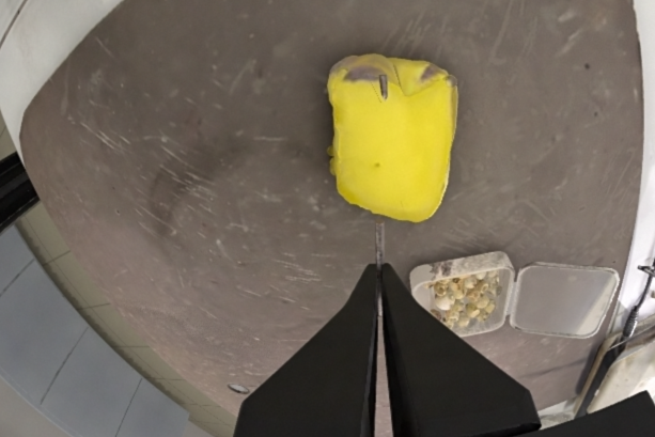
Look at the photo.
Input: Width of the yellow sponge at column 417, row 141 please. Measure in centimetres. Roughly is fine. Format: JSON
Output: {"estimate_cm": 5}
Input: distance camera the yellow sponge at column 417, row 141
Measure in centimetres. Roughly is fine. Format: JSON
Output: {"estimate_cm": 12}
